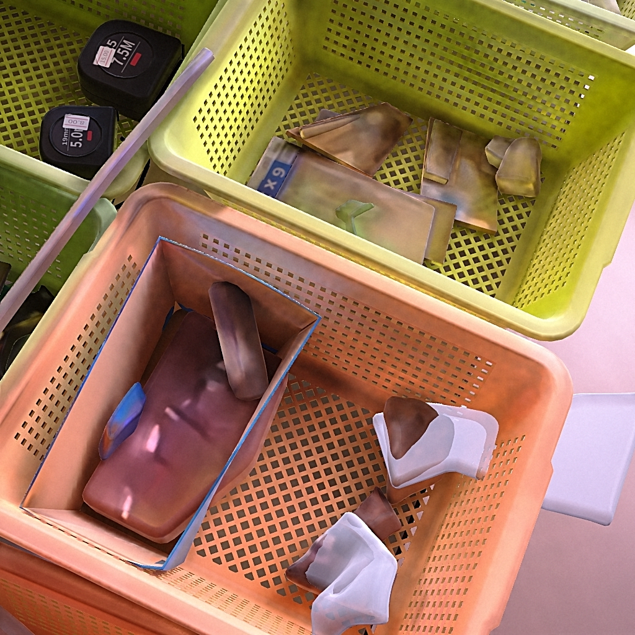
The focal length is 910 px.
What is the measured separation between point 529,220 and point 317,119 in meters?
0.224

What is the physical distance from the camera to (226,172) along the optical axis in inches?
32.84

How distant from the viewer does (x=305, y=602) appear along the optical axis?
2.329 feet

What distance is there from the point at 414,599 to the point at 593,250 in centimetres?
30.3

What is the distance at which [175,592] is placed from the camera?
0.590 m

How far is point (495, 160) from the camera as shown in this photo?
0.858 metres

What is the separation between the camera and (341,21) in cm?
86.3

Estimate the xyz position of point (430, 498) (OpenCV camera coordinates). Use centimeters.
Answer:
(9.3, 15.0, 75.1)

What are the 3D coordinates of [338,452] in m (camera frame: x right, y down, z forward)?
(0.017, 0.113, 0.761)

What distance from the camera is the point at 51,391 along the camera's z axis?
66.4 centimetres

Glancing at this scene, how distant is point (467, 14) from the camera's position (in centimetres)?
80.6

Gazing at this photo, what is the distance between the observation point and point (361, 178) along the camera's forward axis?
0.848 m

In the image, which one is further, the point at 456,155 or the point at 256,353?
the point at 456,155

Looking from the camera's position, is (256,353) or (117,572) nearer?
(117,572)

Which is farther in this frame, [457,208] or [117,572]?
[457,208]

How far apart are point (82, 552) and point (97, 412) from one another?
13.2cm

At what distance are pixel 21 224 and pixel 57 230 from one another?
0.322 feet

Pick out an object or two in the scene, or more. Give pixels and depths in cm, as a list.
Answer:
- green basket [175, 142]: 73.5 cm
- orange basket [197, 598]: 60.0 cm
- long rod [14, 292]: 64.6 cm
